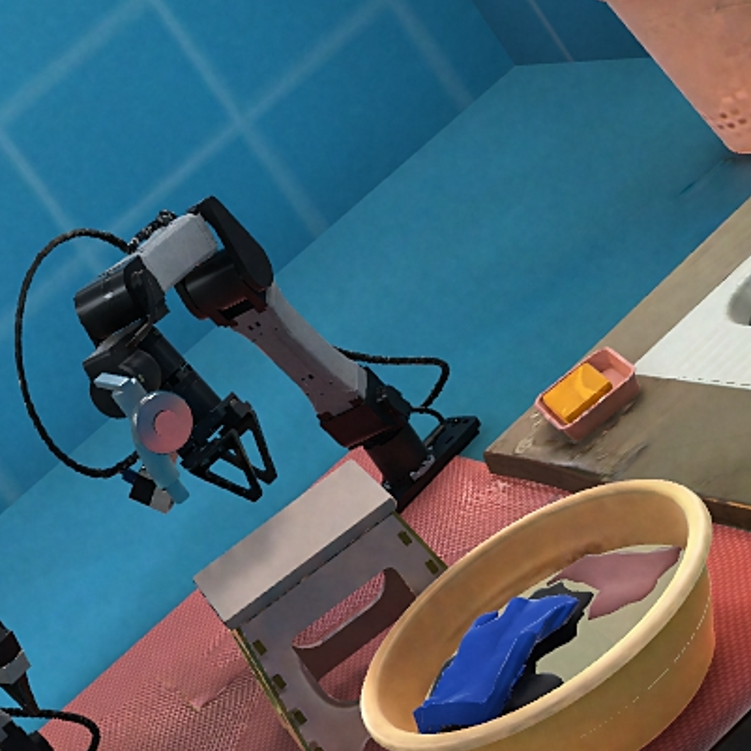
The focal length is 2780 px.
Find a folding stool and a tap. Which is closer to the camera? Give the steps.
Folding stool: at (354, 525), depth ~ 277.5 cm
Tap: at (156, 433), depth ~ 216.6 cm
Compare the depths: 216.6 < 277.5
Closer to the camera: tap
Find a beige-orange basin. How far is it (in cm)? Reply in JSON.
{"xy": [605, 684], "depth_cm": 244.2}
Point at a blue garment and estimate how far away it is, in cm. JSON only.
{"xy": [482, 647], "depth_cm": 261.8}
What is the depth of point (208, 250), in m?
3.062
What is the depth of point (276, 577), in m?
2.781
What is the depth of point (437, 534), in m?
3.160
